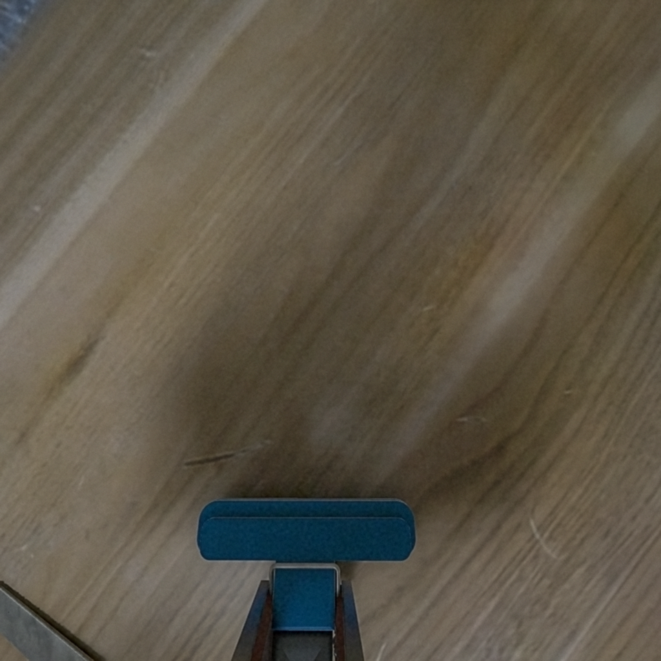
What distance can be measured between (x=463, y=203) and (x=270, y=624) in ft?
0.576

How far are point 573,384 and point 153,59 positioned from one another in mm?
237

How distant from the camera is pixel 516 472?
0.480 ft

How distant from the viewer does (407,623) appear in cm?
14.4

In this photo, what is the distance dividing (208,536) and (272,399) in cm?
5.4

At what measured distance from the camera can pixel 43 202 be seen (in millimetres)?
152

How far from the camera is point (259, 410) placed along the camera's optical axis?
148 mm

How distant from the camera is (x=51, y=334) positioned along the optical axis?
0.150 meters

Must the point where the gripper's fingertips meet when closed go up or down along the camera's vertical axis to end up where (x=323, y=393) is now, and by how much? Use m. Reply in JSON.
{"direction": "up", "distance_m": 0.076}

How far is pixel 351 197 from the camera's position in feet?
0.496

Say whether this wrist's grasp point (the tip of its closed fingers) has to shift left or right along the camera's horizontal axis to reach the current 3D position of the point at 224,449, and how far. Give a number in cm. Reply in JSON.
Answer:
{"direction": "left", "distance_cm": 3.7}

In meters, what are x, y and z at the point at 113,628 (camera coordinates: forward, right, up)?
(0.145, -0.093, -0.127)

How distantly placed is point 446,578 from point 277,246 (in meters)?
0.161

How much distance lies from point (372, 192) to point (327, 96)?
4.8cm

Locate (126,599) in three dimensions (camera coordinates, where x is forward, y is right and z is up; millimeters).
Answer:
(145, -88, -115)

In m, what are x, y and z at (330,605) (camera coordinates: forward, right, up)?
(0.113, 0.000, -0.092)

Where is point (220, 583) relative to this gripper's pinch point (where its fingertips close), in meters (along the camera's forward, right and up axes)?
(0.022, -0.038, -0.005)

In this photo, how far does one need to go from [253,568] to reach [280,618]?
39 millimetres

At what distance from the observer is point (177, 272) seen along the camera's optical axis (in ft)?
0.493

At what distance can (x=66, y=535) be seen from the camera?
0.146 meters

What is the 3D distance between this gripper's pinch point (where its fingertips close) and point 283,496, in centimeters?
4.1

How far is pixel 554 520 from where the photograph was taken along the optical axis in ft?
0.477
